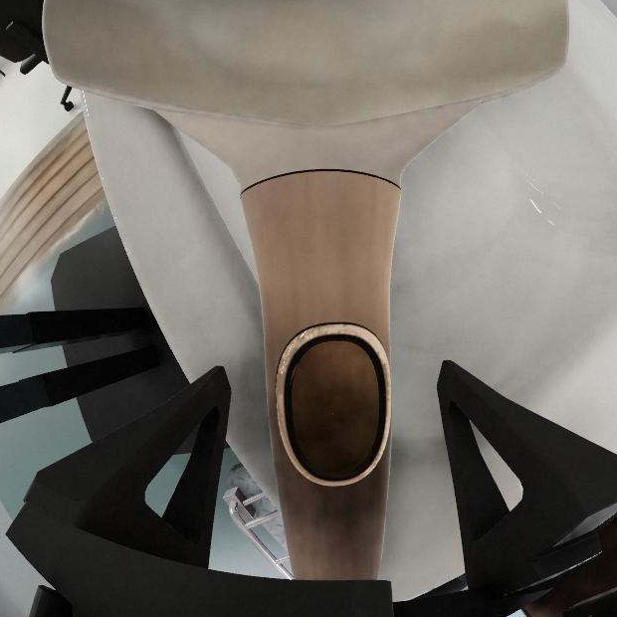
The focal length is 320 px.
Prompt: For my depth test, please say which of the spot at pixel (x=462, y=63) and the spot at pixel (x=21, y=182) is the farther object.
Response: spot at pixel (x=21, y=182)

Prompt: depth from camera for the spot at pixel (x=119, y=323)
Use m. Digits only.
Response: 0.593

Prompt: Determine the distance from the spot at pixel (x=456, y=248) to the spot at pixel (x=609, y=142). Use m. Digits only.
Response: 0.148

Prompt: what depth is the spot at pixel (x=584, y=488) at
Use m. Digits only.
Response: 0.035

